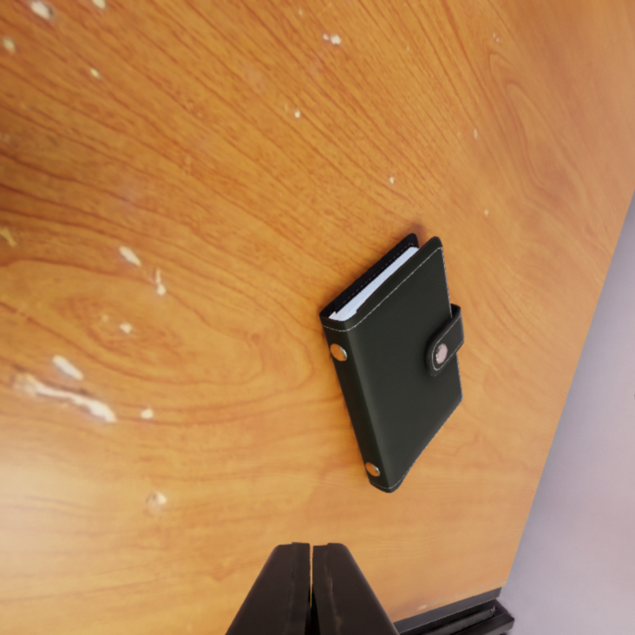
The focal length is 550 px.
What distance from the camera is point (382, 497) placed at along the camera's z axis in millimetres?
298

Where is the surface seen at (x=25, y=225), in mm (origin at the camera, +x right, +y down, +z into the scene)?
(-72, -23, 135)

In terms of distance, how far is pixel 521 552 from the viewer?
1.847 ft

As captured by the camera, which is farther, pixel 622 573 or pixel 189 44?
pixel 622 573

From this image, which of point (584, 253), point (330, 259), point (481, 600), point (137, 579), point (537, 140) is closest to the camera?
point (137, 579)

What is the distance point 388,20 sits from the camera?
217mm

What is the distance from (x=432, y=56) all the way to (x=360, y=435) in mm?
174

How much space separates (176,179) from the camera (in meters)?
0.163

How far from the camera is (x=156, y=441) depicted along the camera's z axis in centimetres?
17.8

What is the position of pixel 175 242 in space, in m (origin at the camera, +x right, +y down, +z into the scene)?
(-0.044, -0.023, 0.167)

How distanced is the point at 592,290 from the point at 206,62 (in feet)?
1.452

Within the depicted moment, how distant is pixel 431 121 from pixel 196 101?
0.131 metres

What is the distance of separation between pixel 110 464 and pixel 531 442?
392mm

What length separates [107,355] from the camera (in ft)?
0.519

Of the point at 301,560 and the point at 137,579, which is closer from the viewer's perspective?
the point at 301,560

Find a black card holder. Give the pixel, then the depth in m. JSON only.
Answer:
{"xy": [410, 351], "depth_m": 0.251}

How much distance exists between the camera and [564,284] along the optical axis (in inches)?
17.28

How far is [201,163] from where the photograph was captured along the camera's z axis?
0.168 metres
